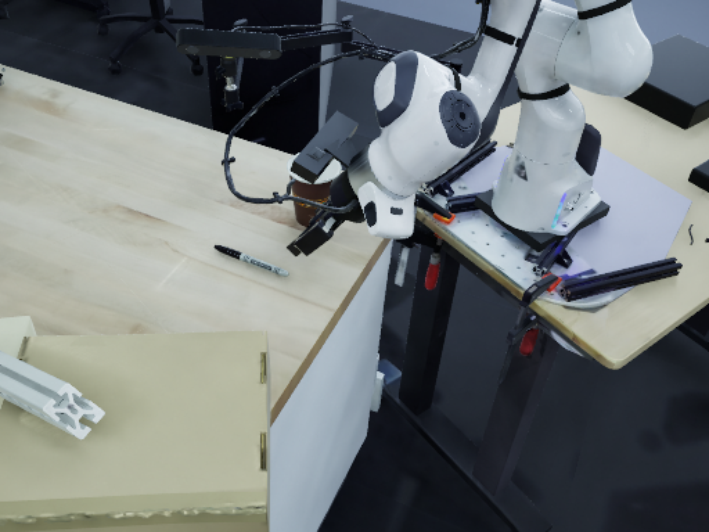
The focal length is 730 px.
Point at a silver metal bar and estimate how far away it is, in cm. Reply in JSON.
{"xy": [39, 401], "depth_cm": 78.5}
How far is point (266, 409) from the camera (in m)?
0.862
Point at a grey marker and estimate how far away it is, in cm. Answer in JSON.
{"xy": [276, 270], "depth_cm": 114.8}
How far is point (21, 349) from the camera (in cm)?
90.3
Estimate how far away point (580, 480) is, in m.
1.916
